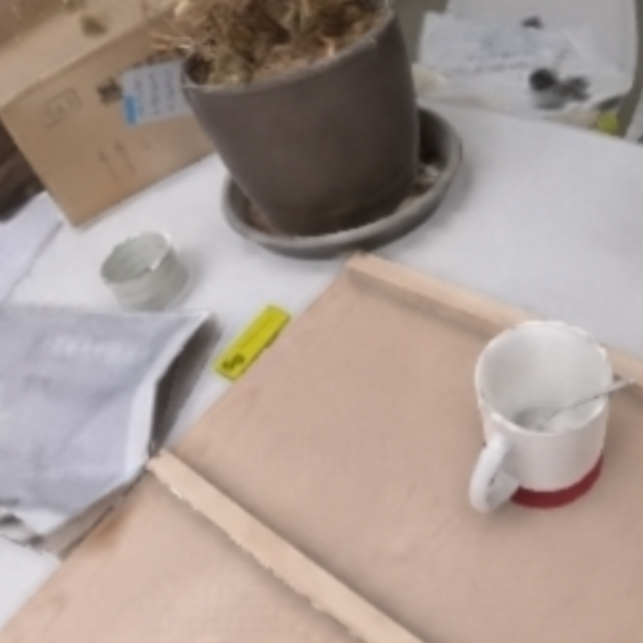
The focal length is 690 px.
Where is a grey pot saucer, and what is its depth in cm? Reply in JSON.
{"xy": [431, 166], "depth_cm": 68.8}
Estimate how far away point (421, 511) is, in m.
0.482
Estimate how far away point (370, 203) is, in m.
0.651
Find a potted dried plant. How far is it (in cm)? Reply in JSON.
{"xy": [298, 86], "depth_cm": 53.1}
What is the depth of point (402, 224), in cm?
63.3
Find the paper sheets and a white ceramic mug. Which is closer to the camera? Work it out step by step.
Paper sheets: pixel (89, 423), depth ≈ 62.1 cm
White ceramic mug: pixel (559, 453), depth ≈ 39.6 cm
Depths: 39.6 < 62.1
Closer: white ceramic mug
